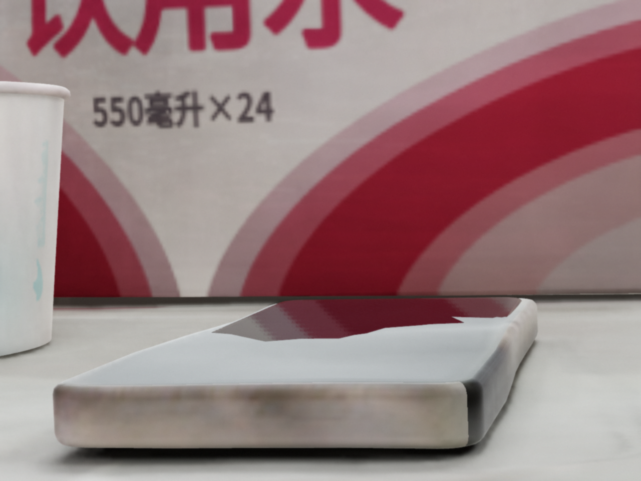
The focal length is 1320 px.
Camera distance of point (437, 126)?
50.1 cm.

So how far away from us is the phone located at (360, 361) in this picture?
25.9 cm.

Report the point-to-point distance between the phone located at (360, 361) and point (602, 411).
4.8 cm.

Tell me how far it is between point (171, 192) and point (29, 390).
21.5 cm.

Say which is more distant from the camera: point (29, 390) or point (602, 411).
Point (29, 390).

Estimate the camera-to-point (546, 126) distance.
48.9 cm.

